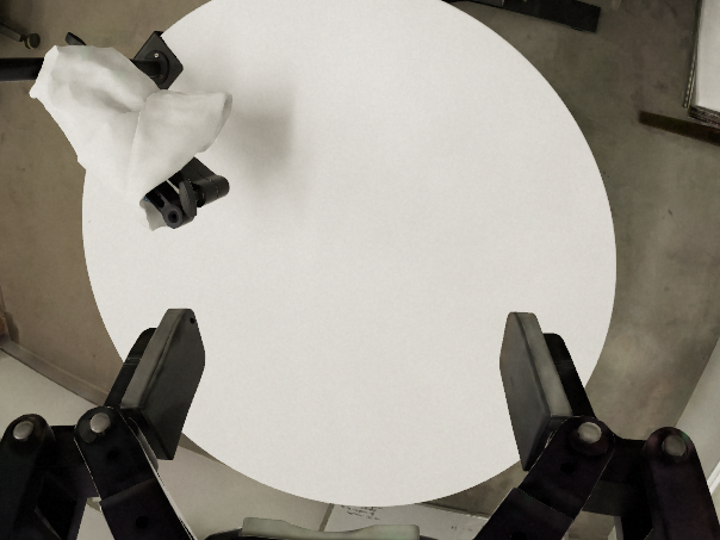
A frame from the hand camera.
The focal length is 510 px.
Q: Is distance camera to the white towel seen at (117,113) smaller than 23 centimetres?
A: Nope
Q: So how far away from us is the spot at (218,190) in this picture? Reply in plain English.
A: Close to 53.4 centimetres.
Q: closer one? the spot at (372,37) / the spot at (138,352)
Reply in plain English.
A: The spot at (138,352), it seems.
